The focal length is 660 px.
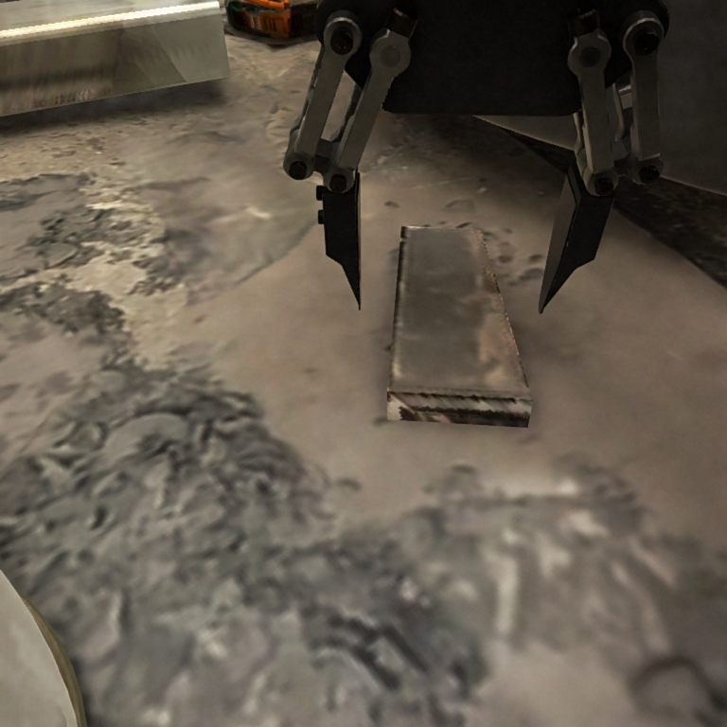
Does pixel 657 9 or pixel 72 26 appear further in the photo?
pixel 72 26

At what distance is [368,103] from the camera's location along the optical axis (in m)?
0.183

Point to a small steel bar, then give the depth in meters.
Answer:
(437, 315), 0.262 meters

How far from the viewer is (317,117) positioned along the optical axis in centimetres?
18.7

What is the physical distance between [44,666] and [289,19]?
530 millimetres

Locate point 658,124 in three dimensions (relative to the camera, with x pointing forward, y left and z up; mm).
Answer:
(184, -83, 67)

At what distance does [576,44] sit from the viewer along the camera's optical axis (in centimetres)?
16.9

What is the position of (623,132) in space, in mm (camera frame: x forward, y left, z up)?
(212, -84, 75)

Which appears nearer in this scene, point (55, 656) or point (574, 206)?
point (55, 656)

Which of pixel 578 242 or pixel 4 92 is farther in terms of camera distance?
pixel 4 92

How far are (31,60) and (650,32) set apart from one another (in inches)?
14.81

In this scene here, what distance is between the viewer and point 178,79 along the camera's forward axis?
1.440ft

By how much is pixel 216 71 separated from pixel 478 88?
1.035ft

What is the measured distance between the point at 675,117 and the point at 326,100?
0.166 m

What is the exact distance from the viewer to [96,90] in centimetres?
42.4

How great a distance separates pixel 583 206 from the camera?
0.215m

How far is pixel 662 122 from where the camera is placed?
274 millimetres

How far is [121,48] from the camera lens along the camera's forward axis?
1.362 ft
